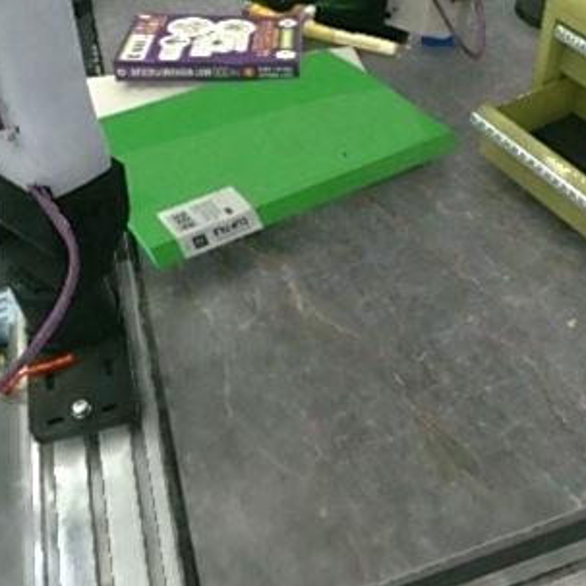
> Which is at a greater distance from the camera, point (x=534, y=293) or the green folder @ (x=192, y=159)?
the green folder @ (x=192, y=159)
> Need the camera-distance difference: the purple book @ (x=180, y=60) minus point (x=509, y=294). Use inches.
7.9 inches
> Which is closer: point (x=267, y=478), point (x=501, y=186)?
point (x=267, y=478)
> camera to the white rectangular board @ (x=103, y=103) distance pls
Use inches.
33.4 inches
> Would you say point (x=294, y=492) sits under 10 inches away from the camera? Write 1 for yes and 0 for no.
0
> Give the depth of point (x=428, y=457) relative to the camera. Use inches.
21.7 inches
